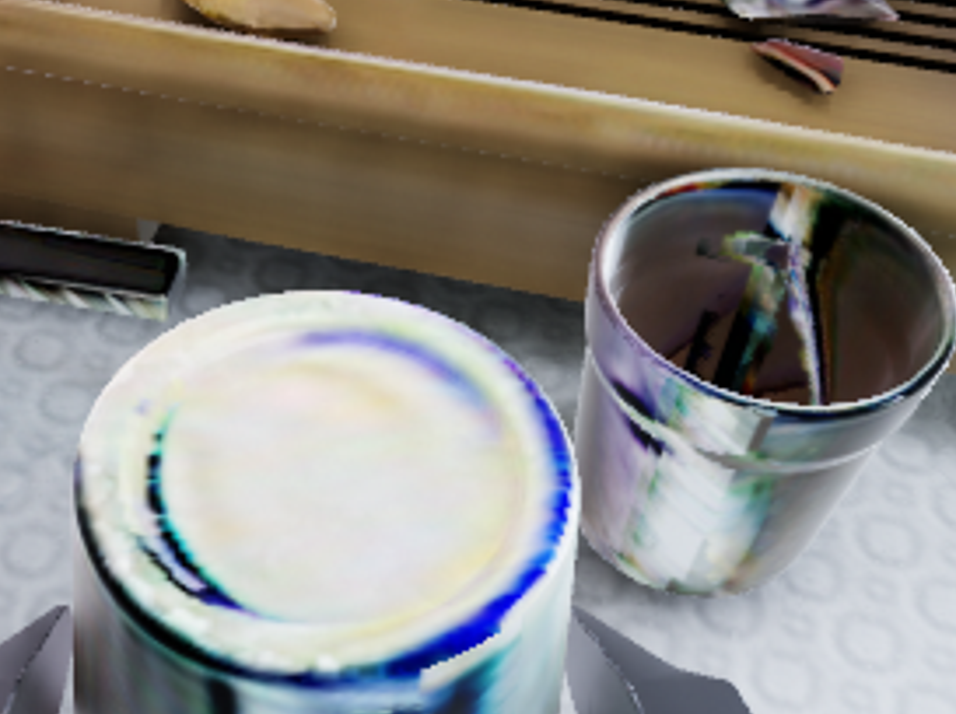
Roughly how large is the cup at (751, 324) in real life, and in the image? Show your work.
Actual size ≈ 9.3 cm
Opposite edges: (587, 538), (853, 194)
Size in the image = √((853 − 587)² + (538 − 194)²) = 435 px
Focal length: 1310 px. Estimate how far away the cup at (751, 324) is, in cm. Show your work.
Depth = focal length × actual size ÷ size in the image = 1310 × 9.3 ÷ 435 = 28.0 cm
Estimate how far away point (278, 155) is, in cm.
32.8
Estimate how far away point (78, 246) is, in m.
0.36
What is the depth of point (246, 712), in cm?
13.1
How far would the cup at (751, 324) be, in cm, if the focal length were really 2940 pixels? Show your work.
Depth = focal length × actual size ÷ size in the image = 2940 × 9.3 ÷ 435 = 62.9 cm
